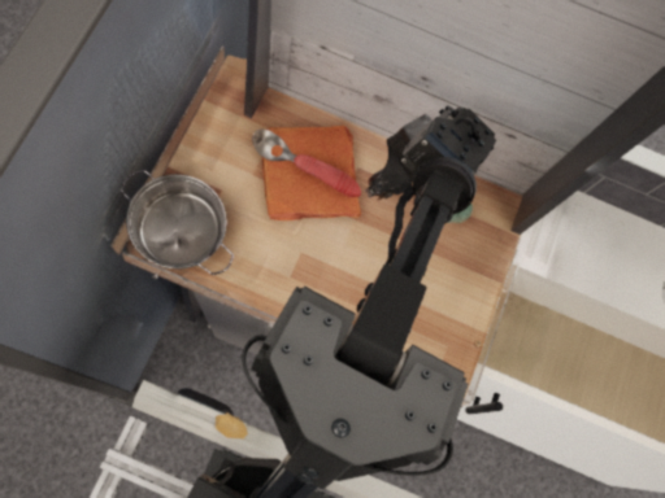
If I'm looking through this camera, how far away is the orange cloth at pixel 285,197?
0.729m

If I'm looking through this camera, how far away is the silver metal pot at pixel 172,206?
0.720m

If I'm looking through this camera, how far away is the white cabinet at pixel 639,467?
0.972m

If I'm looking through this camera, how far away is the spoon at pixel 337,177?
0.730m

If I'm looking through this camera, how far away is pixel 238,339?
1.142m

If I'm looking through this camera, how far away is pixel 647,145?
1.509m

